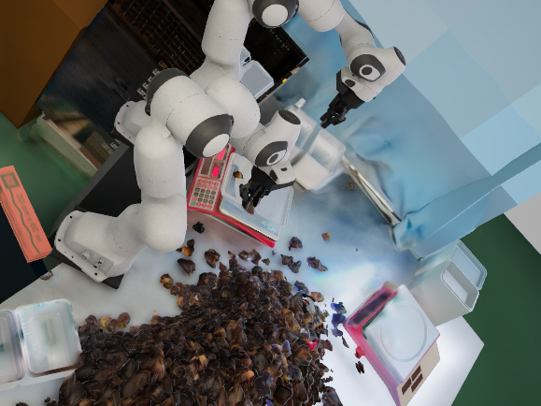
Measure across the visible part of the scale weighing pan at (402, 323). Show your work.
Physical size ≈ 22.5 cm
Opposite edges: (381, 305), (421, 359)
Size in pixels = sqrt((421 - 381)^2 + (359 - 305)^2) = 67 px
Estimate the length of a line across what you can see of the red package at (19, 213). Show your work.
Physical size ≈ 8.0 cm
Opposite edges: (7, 219), (32, 208)
Size in pixels = sqrt((32 - 7)^2 + (219 - 208)^2) = 27 px
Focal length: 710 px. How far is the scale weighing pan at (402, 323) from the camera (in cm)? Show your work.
Distance = focal length * physical size / size in pixels = 710 * 22.5 / 67 = 238.4 cm
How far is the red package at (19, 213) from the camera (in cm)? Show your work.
Distance = focal length * physical size / size in pixels = 710 * 8.0 / 27 = 210.4 cm
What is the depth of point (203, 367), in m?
1.827
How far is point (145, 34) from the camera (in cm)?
241.3
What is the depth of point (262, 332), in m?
1.986
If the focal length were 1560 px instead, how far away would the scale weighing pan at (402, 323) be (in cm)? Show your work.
Distance = focal length * physical size / size in pixels = 1560 * 22.5 / 67 = 523.9 cm
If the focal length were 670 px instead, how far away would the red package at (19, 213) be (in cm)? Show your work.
Distance = focal length * physical size / size in pixels = 670 * 8.0 / 27 = 198.5 cm
